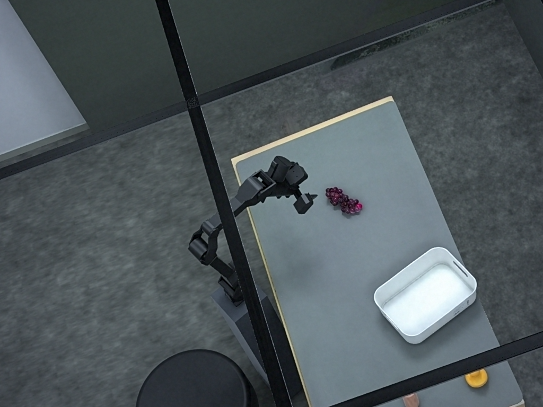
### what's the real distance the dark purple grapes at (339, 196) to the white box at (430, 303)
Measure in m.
0.50

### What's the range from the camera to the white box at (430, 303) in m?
3.90

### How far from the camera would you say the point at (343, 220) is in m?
4.13

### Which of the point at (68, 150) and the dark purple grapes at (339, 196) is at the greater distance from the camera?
dark purple grapes at (339, 196)

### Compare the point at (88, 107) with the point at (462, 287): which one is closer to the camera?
point at (462, 287)

